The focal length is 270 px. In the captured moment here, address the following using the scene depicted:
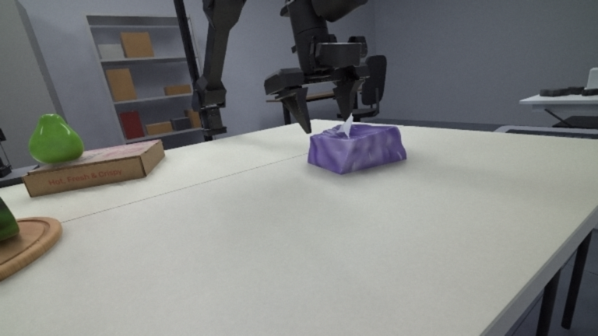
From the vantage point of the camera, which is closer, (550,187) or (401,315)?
(401,315)

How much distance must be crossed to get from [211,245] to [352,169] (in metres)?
0.225

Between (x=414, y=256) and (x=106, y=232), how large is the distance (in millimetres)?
318

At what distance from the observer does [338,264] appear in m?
0.206

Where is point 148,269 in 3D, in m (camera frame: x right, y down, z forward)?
(-0.126, 0.085, 0.229)

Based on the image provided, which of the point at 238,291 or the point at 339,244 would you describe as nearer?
the point at 238,291

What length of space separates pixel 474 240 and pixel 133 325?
0.823ft

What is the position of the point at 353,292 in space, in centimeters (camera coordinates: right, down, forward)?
(3.6, 8.1, 17.9)

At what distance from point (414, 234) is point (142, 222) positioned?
0.297m

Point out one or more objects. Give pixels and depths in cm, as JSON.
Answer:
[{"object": "green pear", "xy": [51, 129], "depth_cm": 47.3}, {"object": "brown pizza box", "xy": [93, 172], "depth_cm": 47.9}]

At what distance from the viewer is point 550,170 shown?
326mm

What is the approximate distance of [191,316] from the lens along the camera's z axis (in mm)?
175

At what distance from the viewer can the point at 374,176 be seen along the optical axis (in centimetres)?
37.6

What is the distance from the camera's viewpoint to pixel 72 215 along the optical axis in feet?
1.200

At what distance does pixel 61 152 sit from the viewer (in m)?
0.475

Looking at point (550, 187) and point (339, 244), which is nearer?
point (339, 244)

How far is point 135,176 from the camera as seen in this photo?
49.8 centimetres

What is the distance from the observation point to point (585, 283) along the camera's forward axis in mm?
1119
